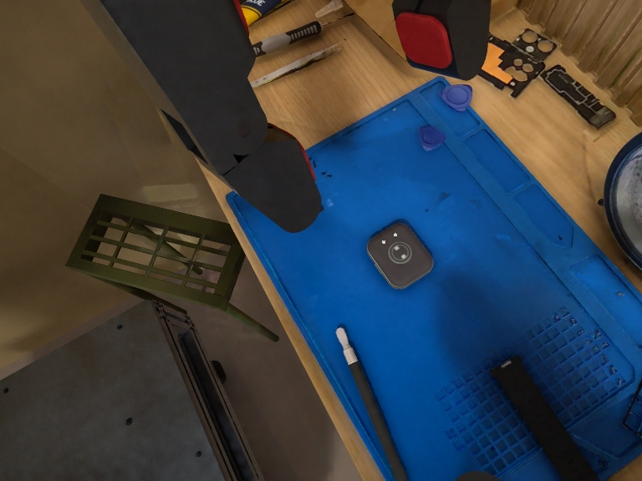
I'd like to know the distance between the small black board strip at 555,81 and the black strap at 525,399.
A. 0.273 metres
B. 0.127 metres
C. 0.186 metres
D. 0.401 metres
A
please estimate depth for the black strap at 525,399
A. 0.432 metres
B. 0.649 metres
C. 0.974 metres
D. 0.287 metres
D
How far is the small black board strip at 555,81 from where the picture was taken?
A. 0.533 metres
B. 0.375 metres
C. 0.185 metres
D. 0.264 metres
B
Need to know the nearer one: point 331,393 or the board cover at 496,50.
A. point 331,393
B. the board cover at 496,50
A
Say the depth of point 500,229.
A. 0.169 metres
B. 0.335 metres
B
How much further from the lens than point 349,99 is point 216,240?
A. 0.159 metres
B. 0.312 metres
B
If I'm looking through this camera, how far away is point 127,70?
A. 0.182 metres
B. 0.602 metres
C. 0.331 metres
B
